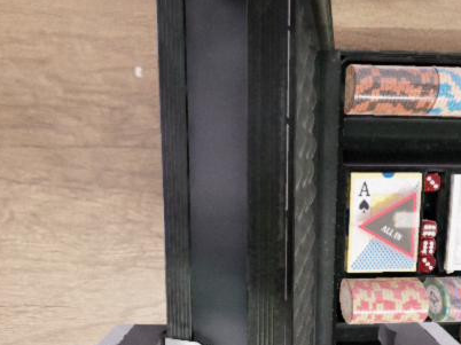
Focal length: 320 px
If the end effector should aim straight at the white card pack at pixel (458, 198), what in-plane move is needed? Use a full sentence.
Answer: The end effector points straight at the white card pack at pixel (458, 198) after shifting 0.171 m to the right and 0.022 m up.
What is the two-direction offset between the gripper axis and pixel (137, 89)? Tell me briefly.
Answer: Shift 0.119 m to the left and 0.119 m up.
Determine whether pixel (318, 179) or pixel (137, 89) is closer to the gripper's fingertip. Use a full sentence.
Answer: In the comparison of pixel (318, 179) and pixel (137, 89), the gripper's nearest is pixel (318, 179).
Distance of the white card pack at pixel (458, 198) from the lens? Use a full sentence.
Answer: The range from the camera to the white card pack at pixel (458, 198) is 0.287 m.
